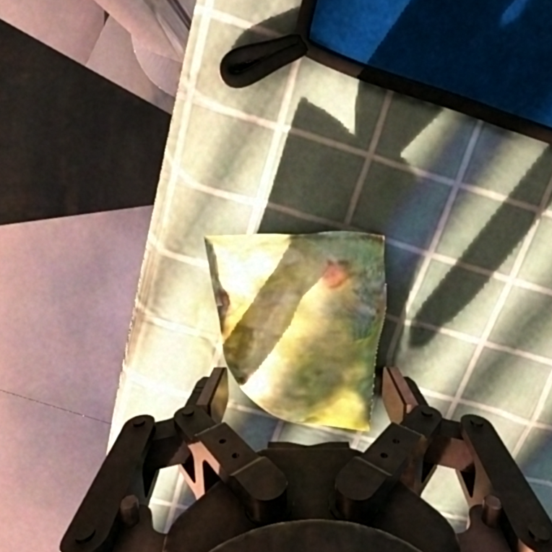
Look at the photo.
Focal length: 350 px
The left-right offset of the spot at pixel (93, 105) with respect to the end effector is 19.5 cm left.
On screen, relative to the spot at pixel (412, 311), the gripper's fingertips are lower.
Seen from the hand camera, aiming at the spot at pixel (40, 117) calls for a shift up.
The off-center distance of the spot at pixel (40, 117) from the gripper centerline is 20.3 cm left.
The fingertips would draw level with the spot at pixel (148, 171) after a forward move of 33.8 cm.
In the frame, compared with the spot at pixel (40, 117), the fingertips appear lower.
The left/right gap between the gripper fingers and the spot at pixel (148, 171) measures 21.7 cm left.
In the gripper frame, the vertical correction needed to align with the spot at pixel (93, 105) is 17.8 cm up.
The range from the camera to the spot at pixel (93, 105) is 33.0 cm.
